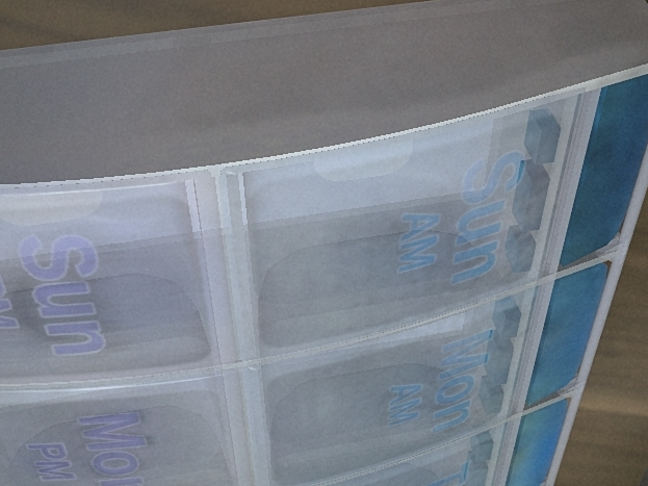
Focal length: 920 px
What distance along the pointing axis separates the jaws from the surface at column 567, row 348 in cm? Leave out the unit.
Answer:
2.0
What's the forward offset of the surface at column 520, row 466 from the fingertips along the tool axis in cm? Leave out the unit.
Answer:
1.8
Looking at the image, does the surface at column 520, row 466 sit to the right of the end effector?
Answer:
yes
Lateral offset, tool tip to the surface at column 567, row 348 in cm? Leave out the unit. Use signs: + is right.
Answer:
4.2
